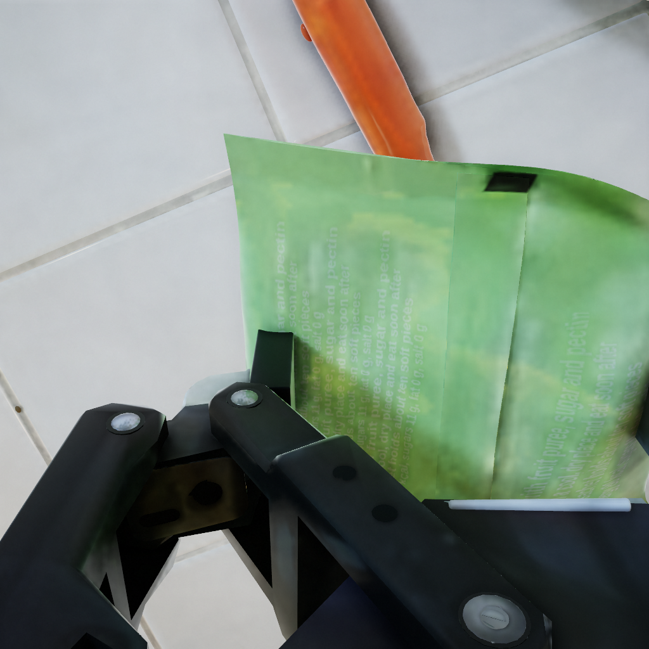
how far pixel (526,555) from pixel (359,552)
(Unit: centimetres) 2.3 cm
Depth reading at pixel (526,555)? (Unit: centimetres) 9.0 cm
What is the depth value of pixel (359,552)? (Unit: centimetres) 8.2 cm
Find the distance between pixel (385,44) and the camera. (Unit: centimetres) 19.5 cm
Give me the range from the camera to pixel (629,626). (Unit: centimetres) 7.9 cm
Is pixel (611,139) more than 50 cm from where the picture was taken? Answer yes or no. No
